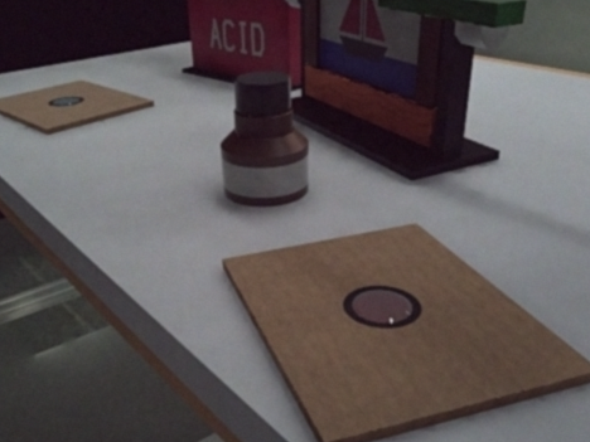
> What depth does the camera see the spot at pixel [313, 423] at (m)? Tell me briefly.
Somewhere near 0.206m.
> What depth does the camera see the stopper @ [257, 86] at (m)? Tell me briefly.
Somewhere near 0.350m.
> What depth does the camera see the square wooden board @ [425, 328] at (m)? Tell me briefly.
Somewhere near 0.253m.
> What depth does the camera see the spot at pixel [301, 53] at (m)? Tell me briefly.
Somewhere near 0.535m.
